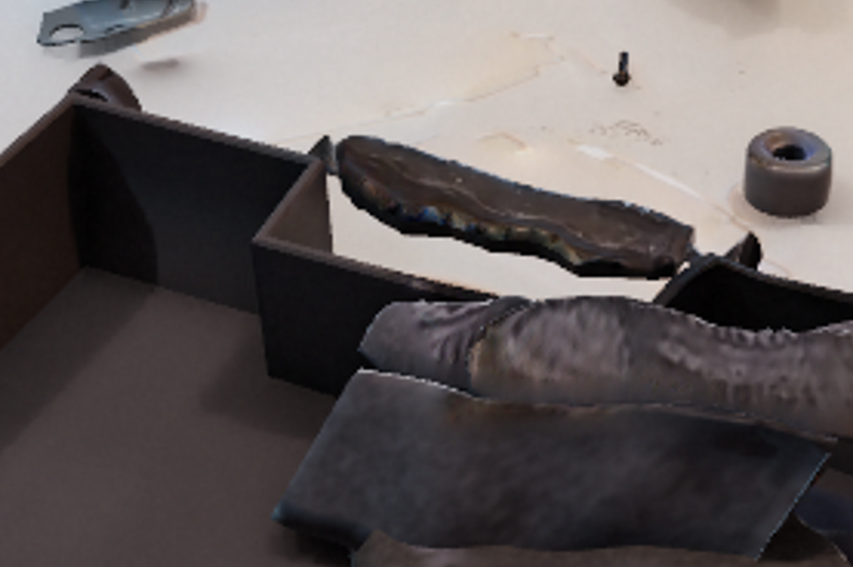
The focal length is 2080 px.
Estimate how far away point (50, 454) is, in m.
0.532
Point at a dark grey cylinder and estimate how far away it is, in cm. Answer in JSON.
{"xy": [786, 152], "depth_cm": 63.0}
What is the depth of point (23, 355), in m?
0.562
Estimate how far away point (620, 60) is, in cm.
68.6
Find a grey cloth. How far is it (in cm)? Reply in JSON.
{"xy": [737, 436], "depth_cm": 47.4}
